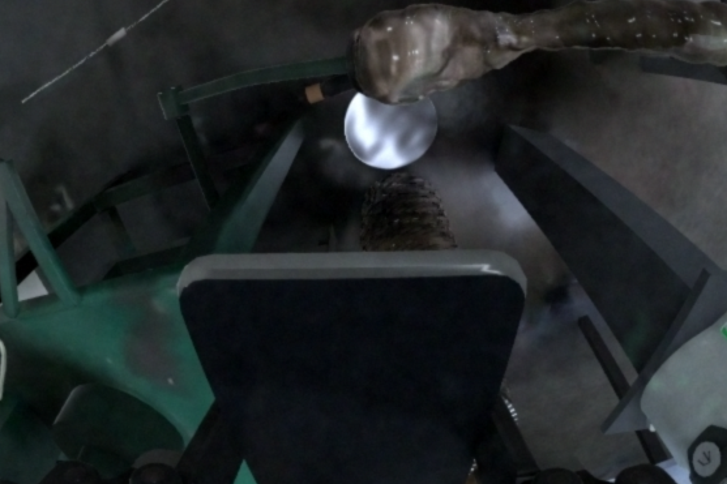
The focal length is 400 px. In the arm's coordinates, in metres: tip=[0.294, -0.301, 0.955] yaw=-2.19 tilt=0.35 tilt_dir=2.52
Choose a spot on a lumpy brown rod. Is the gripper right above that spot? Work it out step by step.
Lumpy brown rod: pixel (406, 64)
Spot straight below the gripper: (367, 76)
Gap right in the image ≈ 0.046 m
Gap up in the image ≈ 0.073 m
Image right, in the arm's axes = (cos(yaw), sin(yaw)) = (cos(-2.19), sin(-2.19)) = (-0.580, -0.814)
Image up, in the arm's axes = (-sin(yaw), cos(yaw)) = (0.814, -0.580)
Move = gap right × image right + gap up × image up = 0.046 × (-0.580, -0.814) + 0.073 × (0.814, -0.580) = (0.033, -0.080) m
New position = tip + move = (0.294, -0.301) + (0.033, -0.080) = (0.327, -0.381) m
Distance to move = √(0.033² + (-0.080)²) = 0.087 m
Lined up (within 0.02 m)? 0.087 ≥ 0.02, so no
